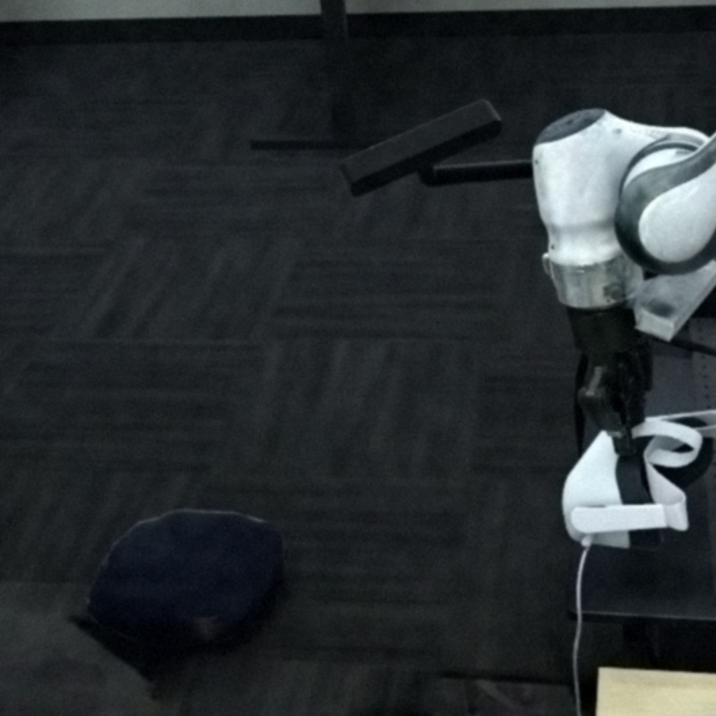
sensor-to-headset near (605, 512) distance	1.4 m
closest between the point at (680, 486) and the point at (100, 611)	the point at (680, 486)
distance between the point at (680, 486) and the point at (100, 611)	1.5 m
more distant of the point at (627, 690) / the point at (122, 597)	the point at (122, 597)
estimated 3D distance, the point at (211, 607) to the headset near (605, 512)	1.4 m
